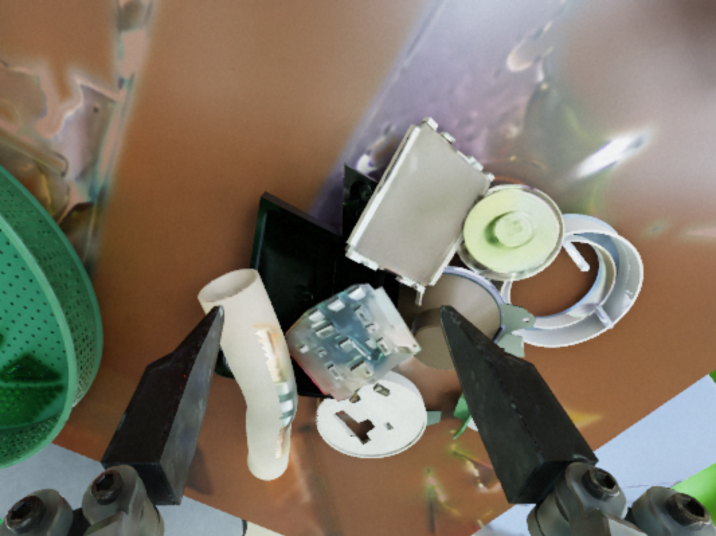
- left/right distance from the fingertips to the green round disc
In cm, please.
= right by 10.3
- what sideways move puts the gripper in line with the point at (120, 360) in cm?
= left by 15.1
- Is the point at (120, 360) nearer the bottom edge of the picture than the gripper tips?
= yes
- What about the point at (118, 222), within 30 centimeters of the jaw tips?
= yes
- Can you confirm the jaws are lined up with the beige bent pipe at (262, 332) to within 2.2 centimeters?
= no
